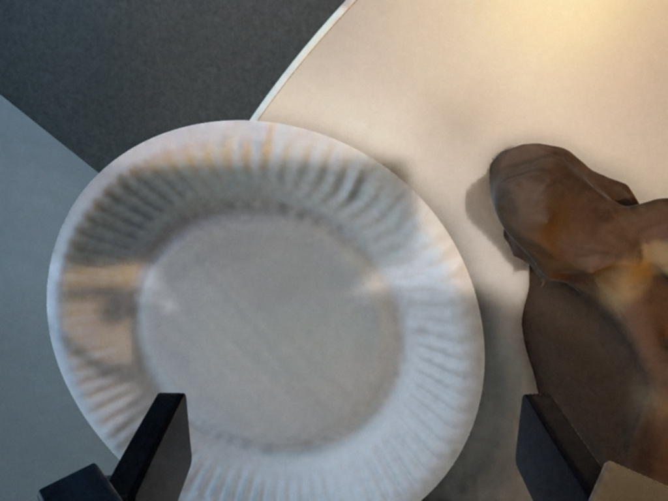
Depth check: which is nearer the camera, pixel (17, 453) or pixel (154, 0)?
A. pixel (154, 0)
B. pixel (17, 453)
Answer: B.
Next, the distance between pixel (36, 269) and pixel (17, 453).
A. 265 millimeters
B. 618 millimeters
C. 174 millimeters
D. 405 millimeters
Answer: D.
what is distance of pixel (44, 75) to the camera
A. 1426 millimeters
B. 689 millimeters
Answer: A.
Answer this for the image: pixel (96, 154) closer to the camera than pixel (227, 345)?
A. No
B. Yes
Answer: A.
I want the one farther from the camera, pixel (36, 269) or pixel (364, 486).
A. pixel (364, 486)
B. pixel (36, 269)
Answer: B.
